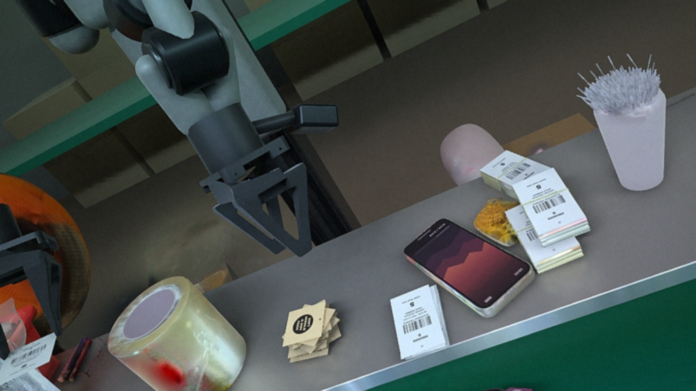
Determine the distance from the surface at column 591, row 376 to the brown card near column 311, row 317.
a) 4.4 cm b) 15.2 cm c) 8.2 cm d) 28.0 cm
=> d)
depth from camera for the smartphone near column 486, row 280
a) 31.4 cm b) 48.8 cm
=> b)
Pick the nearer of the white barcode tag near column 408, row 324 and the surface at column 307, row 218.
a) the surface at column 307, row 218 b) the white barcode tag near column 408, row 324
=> a)
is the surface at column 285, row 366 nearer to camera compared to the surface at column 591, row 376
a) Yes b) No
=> b)
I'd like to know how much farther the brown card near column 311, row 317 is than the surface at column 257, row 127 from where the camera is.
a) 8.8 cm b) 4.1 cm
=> a)
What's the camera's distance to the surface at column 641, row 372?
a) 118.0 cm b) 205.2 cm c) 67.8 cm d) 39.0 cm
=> d)
